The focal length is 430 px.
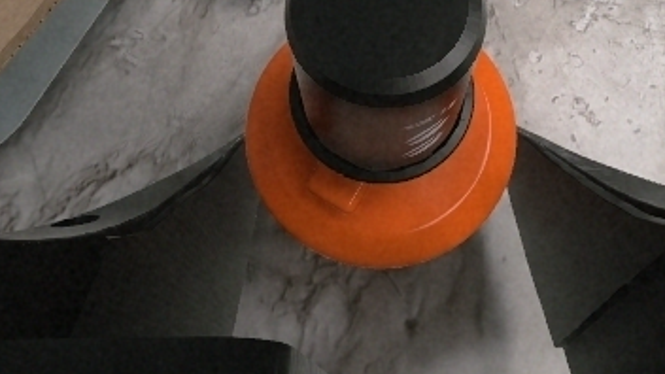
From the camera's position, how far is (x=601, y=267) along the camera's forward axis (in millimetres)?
86

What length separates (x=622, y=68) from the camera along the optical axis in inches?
6.25

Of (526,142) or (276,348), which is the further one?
(526,142)

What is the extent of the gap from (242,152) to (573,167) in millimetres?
92

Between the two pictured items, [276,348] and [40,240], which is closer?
[276,348]

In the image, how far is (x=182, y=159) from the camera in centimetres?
17.6

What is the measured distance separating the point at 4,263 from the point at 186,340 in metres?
0.038

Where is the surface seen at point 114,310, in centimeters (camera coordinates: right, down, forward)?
(-3.4, 1.8, 7.8)

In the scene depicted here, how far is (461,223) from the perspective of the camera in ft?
0.310

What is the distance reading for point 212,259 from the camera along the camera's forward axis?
0.383ft

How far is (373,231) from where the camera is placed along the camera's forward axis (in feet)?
0.311

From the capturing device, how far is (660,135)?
15.5 centimetres

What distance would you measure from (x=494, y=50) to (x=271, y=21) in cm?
9.5

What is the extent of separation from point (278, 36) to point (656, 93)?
6.13 inches

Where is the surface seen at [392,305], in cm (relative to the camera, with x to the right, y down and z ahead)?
(2.3, 3.9, 16.2)

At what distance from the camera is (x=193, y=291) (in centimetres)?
10.7

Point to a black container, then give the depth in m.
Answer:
[401,46], 0.048 m
